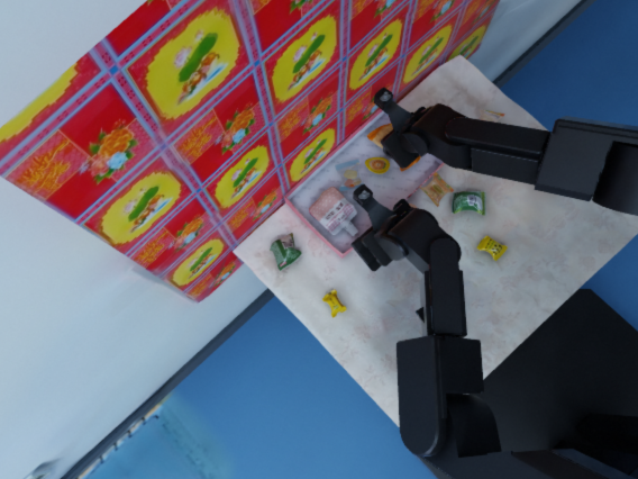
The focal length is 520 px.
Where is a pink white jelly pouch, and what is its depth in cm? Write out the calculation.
Position in the image: (335, 206)
Endpoints: (319, 197), (351, 227)
Span in the image = √((351 − 319)² + (227 − 197)²) = 44 px
True span ≈ 8.9 cm
Depth = focal length × true span / span in the image = 520 × 8.9 / 44 = 105.2 cm
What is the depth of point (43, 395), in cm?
95.7
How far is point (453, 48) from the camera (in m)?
1.104
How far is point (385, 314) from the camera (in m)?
1.011
